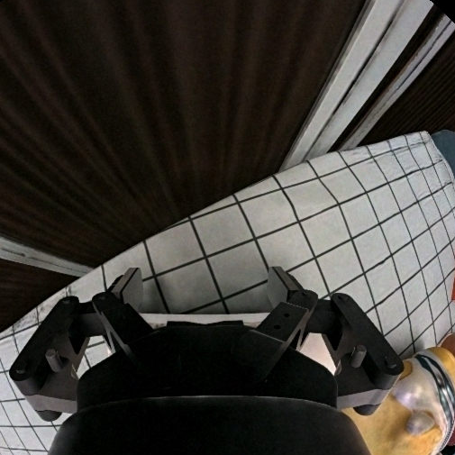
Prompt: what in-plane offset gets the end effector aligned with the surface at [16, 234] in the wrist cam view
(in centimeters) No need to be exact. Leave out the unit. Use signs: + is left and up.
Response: [+31, +1]

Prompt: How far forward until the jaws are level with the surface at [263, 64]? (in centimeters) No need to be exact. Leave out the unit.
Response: 2

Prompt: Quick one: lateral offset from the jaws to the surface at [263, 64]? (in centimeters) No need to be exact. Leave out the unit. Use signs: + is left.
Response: -4

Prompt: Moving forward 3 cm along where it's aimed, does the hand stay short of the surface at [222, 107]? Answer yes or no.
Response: Yes

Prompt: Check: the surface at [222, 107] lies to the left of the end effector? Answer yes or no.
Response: No

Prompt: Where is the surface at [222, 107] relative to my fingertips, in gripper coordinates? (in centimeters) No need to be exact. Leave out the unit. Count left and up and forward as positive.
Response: [-2, +13, +6]

